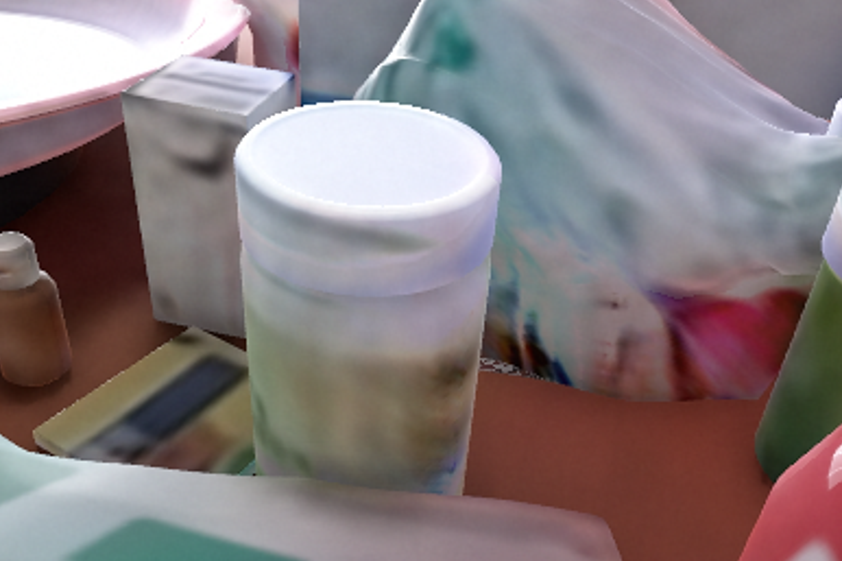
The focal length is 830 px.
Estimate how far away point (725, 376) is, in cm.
24.5
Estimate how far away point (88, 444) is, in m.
0.207
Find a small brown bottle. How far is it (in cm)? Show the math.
Pixel: (29, 359)
Edges: (3, 233), (41, 383)
Size in pixels = √((41 − 3)² + (383 − 233)²) = 155 px
Physical size ≈ 4.2 cm
Distance from the camera = focal length × physical size ÷ size in pixels = 830 × 4.2 ÷ 155 = 22.5 cm
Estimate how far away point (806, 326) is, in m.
0.207
